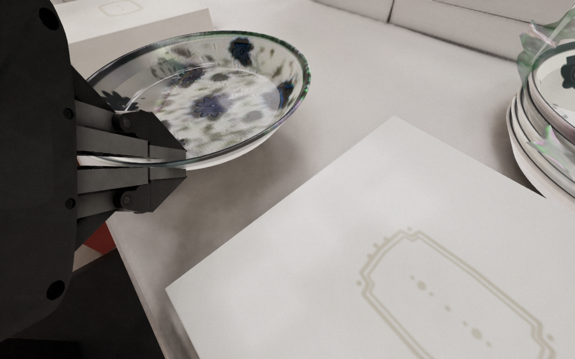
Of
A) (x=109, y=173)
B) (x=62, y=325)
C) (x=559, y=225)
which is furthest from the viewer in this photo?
(x=62, y=325)

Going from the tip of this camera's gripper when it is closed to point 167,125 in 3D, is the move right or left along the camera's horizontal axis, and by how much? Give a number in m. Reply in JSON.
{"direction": "left", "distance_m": 0.019}

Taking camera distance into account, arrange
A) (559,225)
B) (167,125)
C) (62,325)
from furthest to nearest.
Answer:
1. (62,325)
2. (167,125)
3. (559,225)

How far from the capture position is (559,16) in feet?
0.835

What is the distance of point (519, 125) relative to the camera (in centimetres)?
18.3

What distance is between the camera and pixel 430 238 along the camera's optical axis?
13.1 cm

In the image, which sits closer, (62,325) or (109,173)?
(109,173)

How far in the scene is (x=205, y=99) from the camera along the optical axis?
0.717ft

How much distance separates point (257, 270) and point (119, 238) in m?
0.133

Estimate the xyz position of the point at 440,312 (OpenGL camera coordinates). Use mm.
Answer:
(70, -61, -110)

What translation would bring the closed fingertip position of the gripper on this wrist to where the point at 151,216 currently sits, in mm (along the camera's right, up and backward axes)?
(-33, -41, -44)

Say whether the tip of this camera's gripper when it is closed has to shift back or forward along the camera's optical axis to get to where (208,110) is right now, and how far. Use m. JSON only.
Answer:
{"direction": "forward", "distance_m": 0.053}

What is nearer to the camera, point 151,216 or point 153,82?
point 151,216

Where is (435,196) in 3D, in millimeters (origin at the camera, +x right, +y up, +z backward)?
(89, -10, -146)

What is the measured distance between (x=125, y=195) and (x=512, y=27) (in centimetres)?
42.5

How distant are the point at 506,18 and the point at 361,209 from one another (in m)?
0.331

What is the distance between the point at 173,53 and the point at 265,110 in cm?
12.7

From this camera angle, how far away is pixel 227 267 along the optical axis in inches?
4.99

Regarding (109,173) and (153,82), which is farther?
(153,82)

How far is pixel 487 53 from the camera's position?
12.52 inches

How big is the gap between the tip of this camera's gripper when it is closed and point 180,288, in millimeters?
77

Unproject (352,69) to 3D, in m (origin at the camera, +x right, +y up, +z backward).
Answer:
(0.084, 0.142, -0.313)

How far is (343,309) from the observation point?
4.44 inches

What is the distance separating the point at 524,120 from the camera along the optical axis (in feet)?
0.575

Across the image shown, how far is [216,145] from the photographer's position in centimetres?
17.9

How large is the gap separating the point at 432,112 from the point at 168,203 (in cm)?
27.4

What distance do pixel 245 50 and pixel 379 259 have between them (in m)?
0.228
